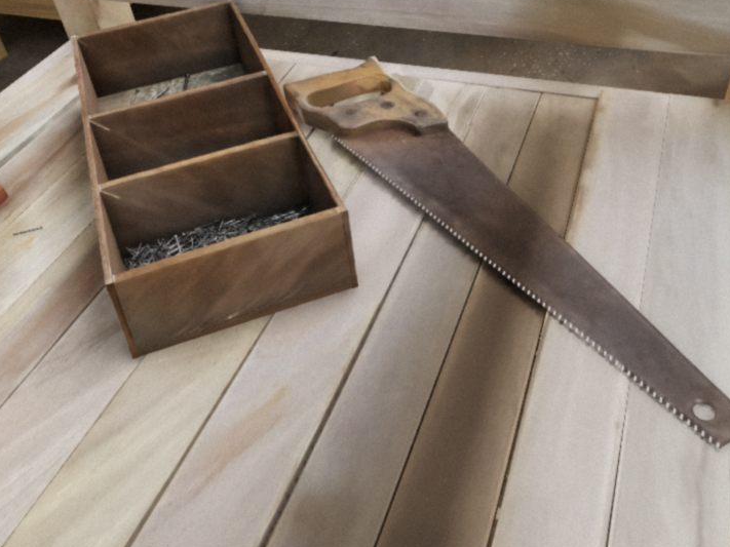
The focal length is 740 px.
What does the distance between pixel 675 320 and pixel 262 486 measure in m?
0.290

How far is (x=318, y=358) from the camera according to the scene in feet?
1.663

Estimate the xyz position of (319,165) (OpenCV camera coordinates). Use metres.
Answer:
(-0.033, -0.079, 0.541)

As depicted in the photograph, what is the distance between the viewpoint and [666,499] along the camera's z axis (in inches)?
16.14

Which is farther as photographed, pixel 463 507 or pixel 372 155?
pixel 372 155

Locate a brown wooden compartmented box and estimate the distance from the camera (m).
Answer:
(237, 103), 0.653 m

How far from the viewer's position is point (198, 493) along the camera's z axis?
443 millimetres

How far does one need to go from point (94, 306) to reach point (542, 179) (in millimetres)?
374

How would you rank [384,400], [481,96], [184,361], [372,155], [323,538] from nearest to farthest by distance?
[323,538] → [384,400] → [184,361] → [372,155] → [481,96]

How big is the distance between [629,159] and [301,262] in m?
0.300

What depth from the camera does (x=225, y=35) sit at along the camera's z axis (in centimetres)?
78.0

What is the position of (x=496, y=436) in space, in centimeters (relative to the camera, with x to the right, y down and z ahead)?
(8.0, 9.9, 45.1)

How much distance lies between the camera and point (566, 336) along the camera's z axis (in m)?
0.495

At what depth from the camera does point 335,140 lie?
69.2cm

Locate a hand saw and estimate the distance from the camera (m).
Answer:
(461, 201), 0.596 m

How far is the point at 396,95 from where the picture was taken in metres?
0.699

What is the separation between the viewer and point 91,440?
0.476 m

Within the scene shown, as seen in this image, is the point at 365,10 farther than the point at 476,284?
Yes

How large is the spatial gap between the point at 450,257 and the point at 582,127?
20.8 centimetres
